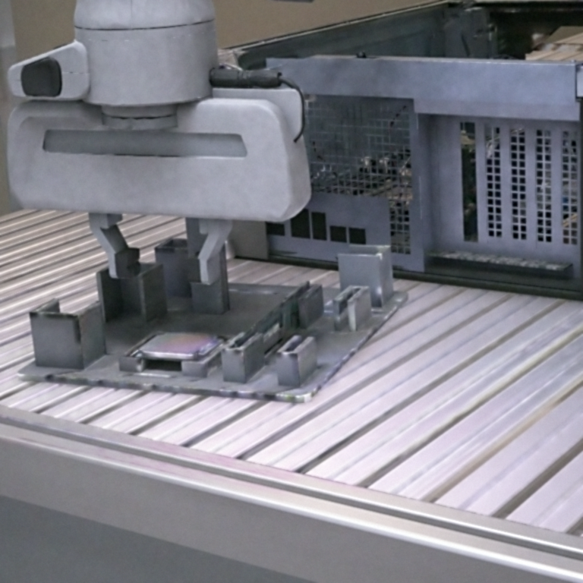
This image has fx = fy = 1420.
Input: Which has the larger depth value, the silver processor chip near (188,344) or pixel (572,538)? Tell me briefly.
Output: The silver processor chip near (188,344), by depth.
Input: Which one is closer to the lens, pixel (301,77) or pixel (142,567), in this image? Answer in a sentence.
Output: It's pixel (142,567).
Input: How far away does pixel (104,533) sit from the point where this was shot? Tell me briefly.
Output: 84.7 cm or so.
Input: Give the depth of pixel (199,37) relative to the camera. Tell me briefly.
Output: Roughly 86.3 cm.
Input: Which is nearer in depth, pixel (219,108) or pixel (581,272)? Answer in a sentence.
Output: Pixel (219,108) is closest.
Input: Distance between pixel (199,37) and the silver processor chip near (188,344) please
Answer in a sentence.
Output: The distance is about 20.4 cm.
